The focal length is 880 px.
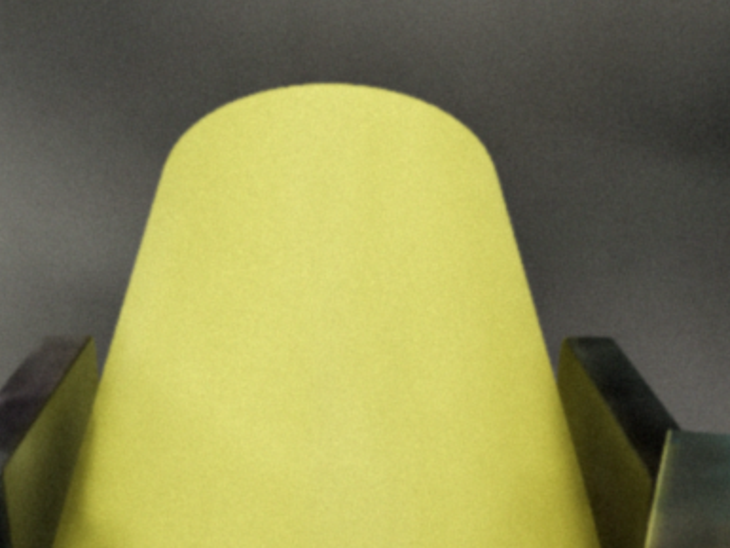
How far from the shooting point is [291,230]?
108 mm

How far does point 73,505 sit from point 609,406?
65 millimetres

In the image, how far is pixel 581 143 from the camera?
0.226m

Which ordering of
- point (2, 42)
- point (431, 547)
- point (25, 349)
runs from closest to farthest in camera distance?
point (431, 547), point (25, 349), point (2, 42)

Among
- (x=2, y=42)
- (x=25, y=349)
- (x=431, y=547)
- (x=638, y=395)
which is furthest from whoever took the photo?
(x=2, y=42)

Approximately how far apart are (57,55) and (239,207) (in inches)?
5.45

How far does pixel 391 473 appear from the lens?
0.292 feet

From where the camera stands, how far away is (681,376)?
20.9cm

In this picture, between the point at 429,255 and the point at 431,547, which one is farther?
the point at 429,255

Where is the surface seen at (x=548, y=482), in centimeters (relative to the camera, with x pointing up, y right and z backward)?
(-2.4, 2.1, -10.0)

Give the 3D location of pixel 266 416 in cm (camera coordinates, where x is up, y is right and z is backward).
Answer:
(-1.5, -1.1, -9.3)

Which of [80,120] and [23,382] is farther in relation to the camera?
[80,120]

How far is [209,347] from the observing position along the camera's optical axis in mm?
100

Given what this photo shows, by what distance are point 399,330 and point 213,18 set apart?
157mm

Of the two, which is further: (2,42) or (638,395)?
(2,42)

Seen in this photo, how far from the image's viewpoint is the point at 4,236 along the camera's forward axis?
0.210 m

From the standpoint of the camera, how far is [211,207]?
0.377ft

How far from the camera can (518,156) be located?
224mm

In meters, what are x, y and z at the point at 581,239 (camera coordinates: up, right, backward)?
(0.008, 0.053, -0.218)

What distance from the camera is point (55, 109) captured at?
0.221m

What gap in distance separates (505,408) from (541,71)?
15.0cm

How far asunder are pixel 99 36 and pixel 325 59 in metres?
0.059

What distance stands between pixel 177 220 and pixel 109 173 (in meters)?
0.107
